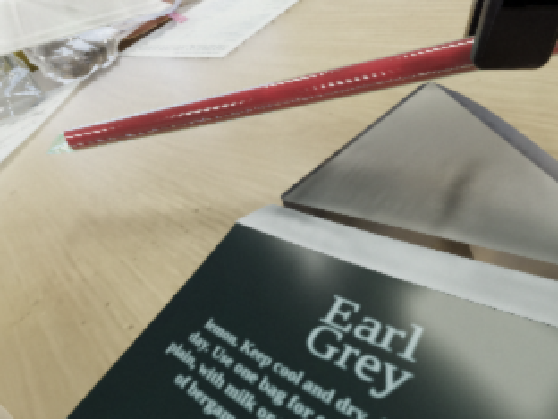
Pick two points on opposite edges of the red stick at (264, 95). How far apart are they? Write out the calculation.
Physical span ≈ 19.0 cm
Edges: (53, 138), (470, 54)
Span in the image = √((470 - 53)² + (138 - 54)²) = 425 px
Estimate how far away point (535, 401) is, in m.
0.04
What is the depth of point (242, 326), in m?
0.06
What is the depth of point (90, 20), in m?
0.45
